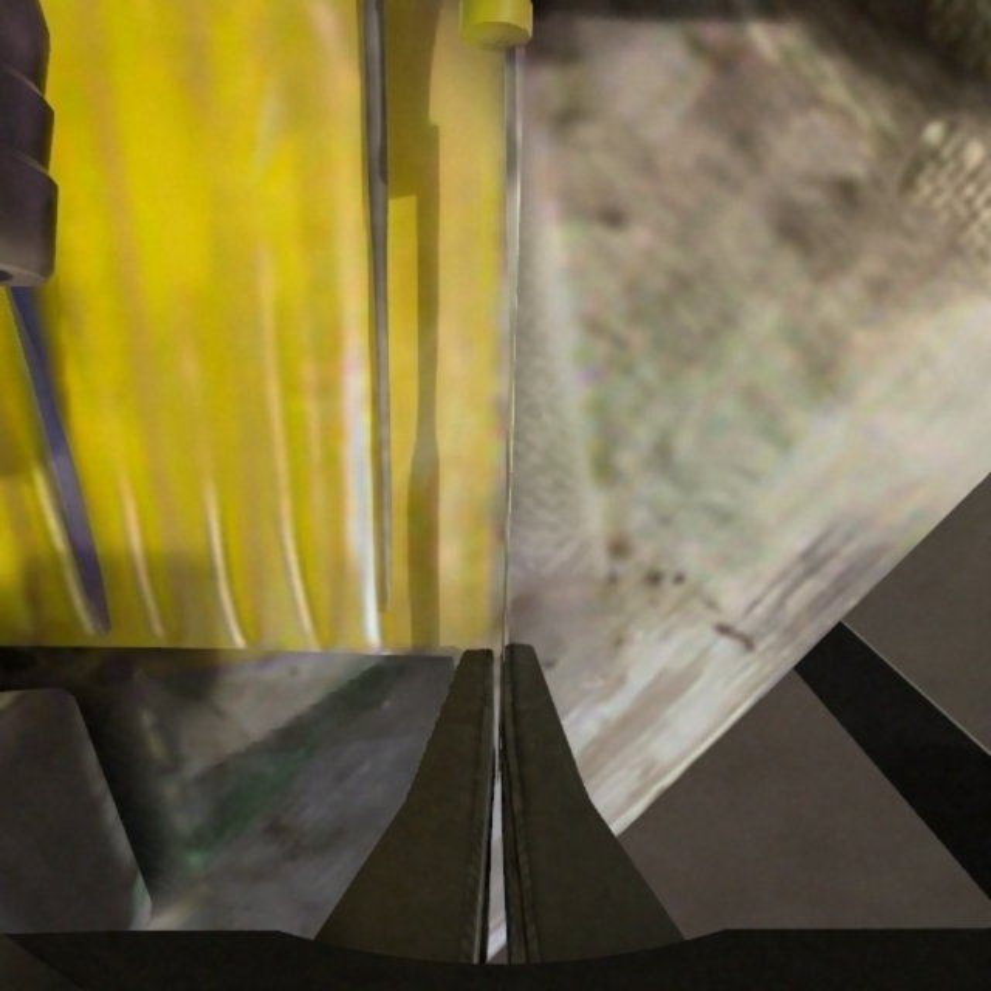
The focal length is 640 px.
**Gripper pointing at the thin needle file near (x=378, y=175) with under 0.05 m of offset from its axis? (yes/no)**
no

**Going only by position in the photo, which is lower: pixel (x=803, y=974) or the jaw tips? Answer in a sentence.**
In the photo, pixel (x=803, y=974) appears lower than the jaw tips.

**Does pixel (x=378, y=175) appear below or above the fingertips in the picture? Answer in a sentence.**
Pixel (x=378, y=175) appears above the fingertips in the picture.

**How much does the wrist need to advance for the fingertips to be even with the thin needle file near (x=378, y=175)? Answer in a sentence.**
To be level with the thin needle file near (x=378, y=175), the gripper must still advance 0.035 m.

